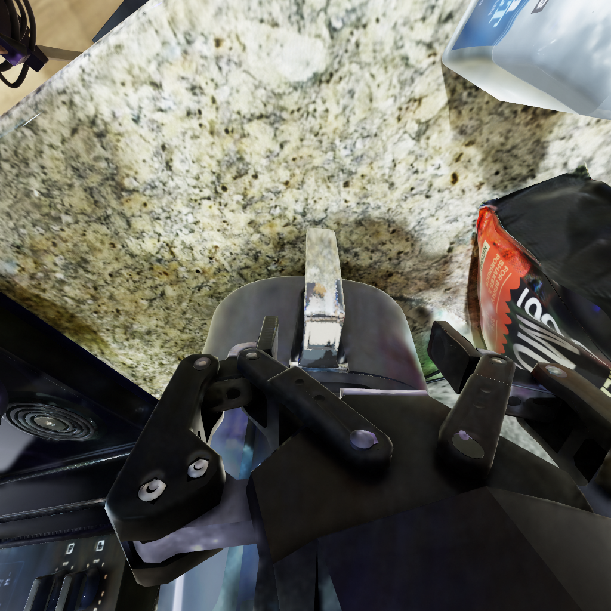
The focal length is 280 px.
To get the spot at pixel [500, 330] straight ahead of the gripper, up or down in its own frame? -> down
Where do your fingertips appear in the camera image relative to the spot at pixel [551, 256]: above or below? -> below
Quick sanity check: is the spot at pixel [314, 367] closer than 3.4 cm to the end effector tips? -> no
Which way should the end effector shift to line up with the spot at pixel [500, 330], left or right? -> right
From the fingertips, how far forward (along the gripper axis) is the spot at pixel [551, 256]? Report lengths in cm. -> 8.2 cm
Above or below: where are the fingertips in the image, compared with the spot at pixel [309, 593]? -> above
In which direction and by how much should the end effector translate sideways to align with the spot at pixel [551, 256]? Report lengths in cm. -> right by 18.4 cm
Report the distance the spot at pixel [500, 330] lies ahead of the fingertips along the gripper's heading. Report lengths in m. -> 0.131 m
